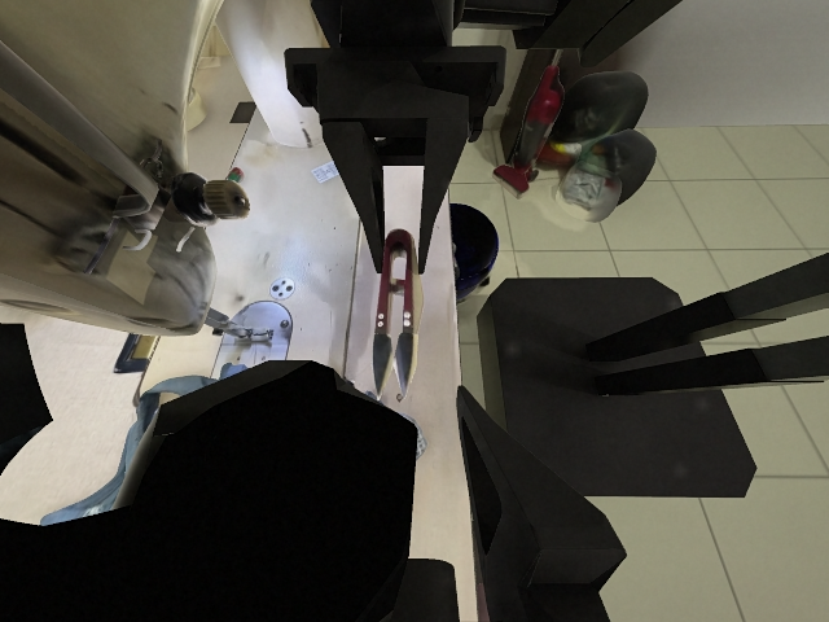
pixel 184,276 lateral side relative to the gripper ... left
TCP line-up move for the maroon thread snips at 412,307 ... right by 0.007 meters, then up by 0.032 meters
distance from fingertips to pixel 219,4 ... 0.260 meters
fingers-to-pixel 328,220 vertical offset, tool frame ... up by 0.059 meters
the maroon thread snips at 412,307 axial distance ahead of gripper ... 0.039 meters
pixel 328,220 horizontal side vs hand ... left
